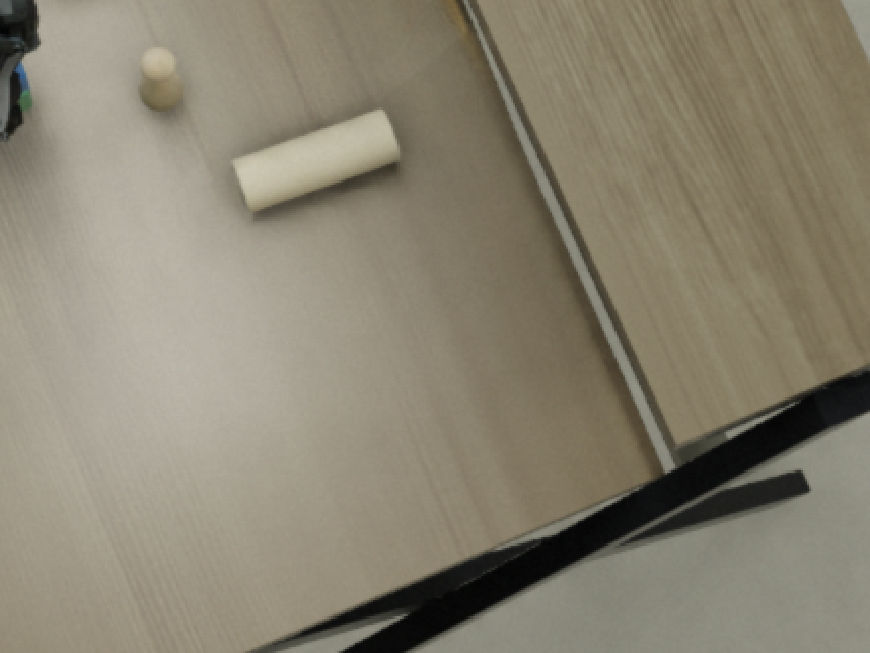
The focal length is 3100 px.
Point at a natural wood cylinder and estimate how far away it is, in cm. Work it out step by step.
Pixel: (315, 163)
Edges: (237, 187), (393, 133)
Size in pixels = √((393 − 237)² + (187 − 133)²) = 165 px
Actual size ≈ 9.1 cm
Depth = focal length × actual size / size in pixels = 3100 × 9.1 / 165 = 171.0 cm
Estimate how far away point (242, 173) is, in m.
1.709
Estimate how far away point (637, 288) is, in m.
1.606
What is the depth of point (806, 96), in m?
1.632
